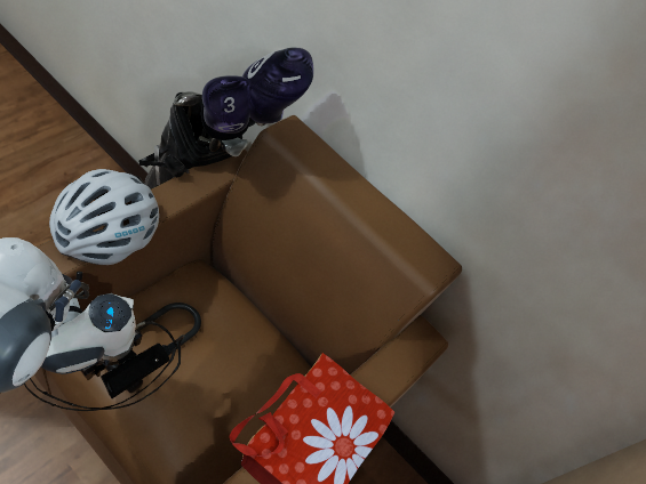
Let me know the depth of the red bag at (x=333, y=435).
(1) 286 centimetres
(2) 120 centimetres
(3) 185 centimetres
(4) 78 centimetres
2

So how far is the white helmet at (x=74, y=241) from the golf club at (x=226, y=122)?
(1) 40 centimetres
(2) 58 centimetres
1

what depth is the golf club at (x=226, y=122) at
(1) 245 centimetres
(2) 124 centimetres
2

Compute the depth of the white helmet at (x=74, y=241) in camera coordinates.
(1) 178 centimetres
(2) 86 centimetres
(3) 124 centimetres
3

How far off is the point at (x=18, y=384) from whoever took this picture?
(1) 65 centimetres
(2) 126 centimetres
1

